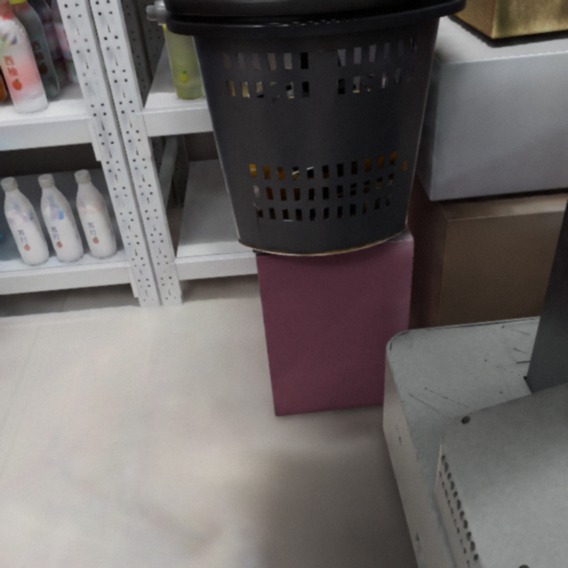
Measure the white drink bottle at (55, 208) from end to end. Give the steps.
Actual size ≈ 20.8 cm
Endpoints: (44, 174), (73, 260)
Apparent size = √((73 - 44)² + (260 - 174)²) = 91 px
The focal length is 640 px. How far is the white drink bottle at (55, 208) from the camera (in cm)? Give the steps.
Depth = focal length × actual size / apparent size = 640 × 20.8 / 91 = 146.3 cm
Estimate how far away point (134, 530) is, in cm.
106.5
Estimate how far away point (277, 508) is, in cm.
107.7
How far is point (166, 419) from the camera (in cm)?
125.0
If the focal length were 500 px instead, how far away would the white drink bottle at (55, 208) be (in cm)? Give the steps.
Depth = focal length × actual size / apparent size = 500 × 20.8 / 91 = 114.3 cm
